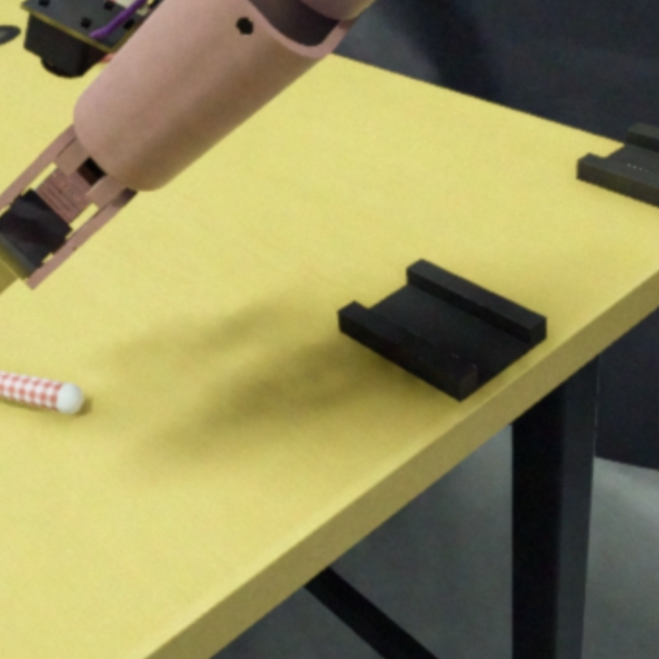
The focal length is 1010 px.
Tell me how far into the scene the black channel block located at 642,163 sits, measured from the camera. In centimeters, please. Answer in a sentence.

Relative to the camera, the black channel block located at 642,163 sits at a depth of 58.6 cm.

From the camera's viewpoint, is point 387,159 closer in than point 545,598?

yes

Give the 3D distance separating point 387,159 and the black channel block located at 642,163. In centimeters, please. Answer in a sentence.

The black channel block located at 642,163 lies at a distance from point 387,159 of about 14.8 cm.

